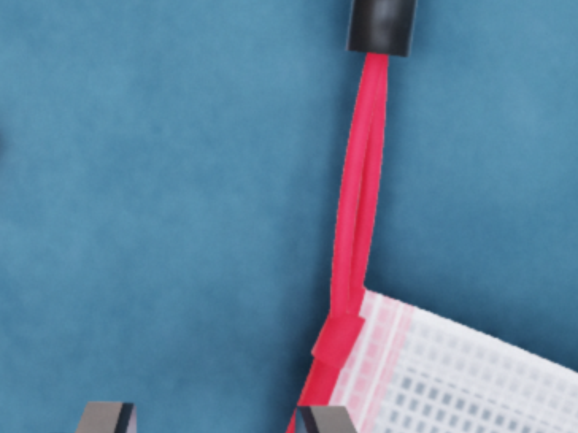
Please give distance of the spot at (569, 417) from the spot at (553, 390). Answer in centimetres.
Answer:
Measured point to point, the spot at (569, 417) and the spot at (553, 390) are 0.6 cm apart.
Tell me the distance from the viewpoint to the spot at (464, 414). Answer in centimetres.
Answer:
The image puts the spot at (464, 414) at a depth of 20.6 cm.
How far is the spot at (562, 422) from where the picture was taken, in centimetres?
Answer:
The range from the camera to the spot at (562, 422) is 20.8 cm.
